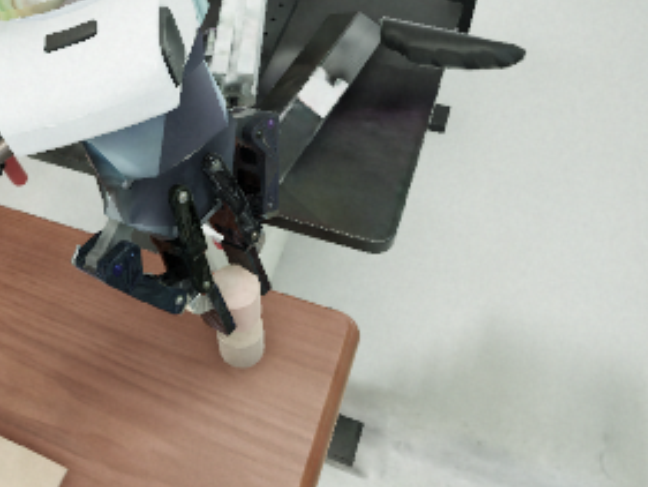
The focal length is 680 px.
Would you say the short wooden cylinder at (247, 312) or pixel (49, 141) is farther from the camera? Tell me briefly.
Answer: The short wooden cylinder at (247, 312), it's more distant.
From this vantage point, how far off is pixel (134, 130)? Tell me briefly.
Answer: Maybe 28.0 centimeters.
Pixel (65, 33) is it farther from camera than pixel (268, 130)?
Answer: no
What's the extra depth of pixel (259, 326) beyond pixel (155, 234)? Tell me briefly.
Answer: About 10.1 centimeters.
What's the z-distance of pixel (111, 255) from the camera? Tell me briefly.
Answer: The depth is 30.5 centimeters.
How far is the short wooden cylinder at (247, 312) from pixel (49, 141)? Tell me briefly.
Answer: They're about 19.3 centimeters apart.
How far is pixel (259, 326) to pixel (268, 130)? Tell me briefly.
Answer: Roughly 12.9 centimeters.
